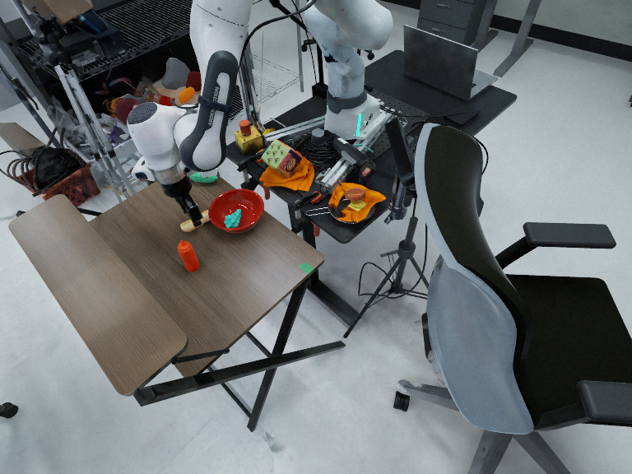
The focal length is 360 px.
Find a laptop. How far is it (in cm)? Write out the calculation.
Pixel: (448, 76)
Endpoints: (404, 46), (492, 83)
Size in pixels = sqrt((492 - 404)^2 + (83 - 46)^2) = 95 px
True size ≈ 38.5 cm
Depth = focal length * true size / size in pixels = 360 * 38.5 / 95 = 145.9 cm
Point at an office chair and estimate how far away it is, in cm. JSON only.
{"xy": [500, 355], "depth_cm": 64.3}
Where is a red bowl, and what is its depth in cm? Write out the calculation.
Pixel: (234, 198)
Endpoints: (208, 210), (263, 210)
Size in pixels = 263 - 208 = 55 px
True size ≈ 15.8 cm
Depth = focal length * true size / size in pixels = 360 * 15.8 / 55 = 103.4 cm
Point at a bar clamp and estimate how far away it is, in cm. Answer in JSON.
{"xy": [297, 205], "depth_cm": 105.3}
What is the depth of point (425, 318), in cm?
115.3
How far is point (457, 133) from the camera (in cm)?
72.4
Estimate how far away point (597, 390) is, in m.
0.775
